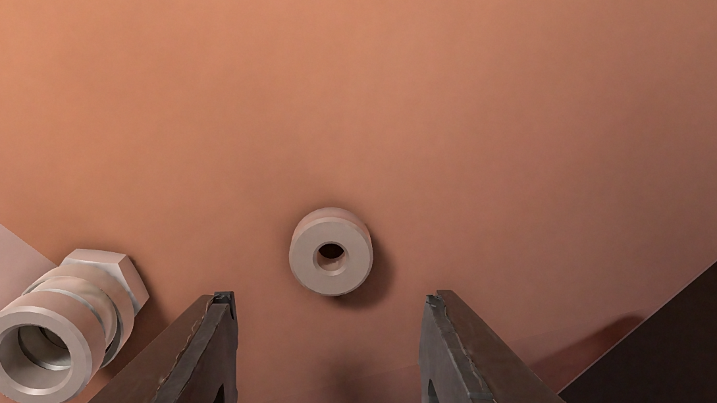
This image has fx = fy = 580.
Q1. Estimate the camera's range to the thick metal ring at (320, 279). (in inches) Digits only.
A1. 4.6

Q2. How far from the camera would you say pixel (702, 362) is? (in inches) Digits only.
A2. 39.7

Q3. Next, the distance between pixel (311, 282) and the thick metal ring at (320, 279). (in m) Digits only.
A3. 0.002

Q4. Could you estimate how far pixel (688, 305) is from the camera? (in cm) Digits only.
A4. 98.1

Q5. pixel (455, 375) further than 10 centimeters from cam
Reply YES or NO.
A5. NO.

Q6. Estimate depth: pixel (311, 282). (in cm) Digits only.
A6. 11.7

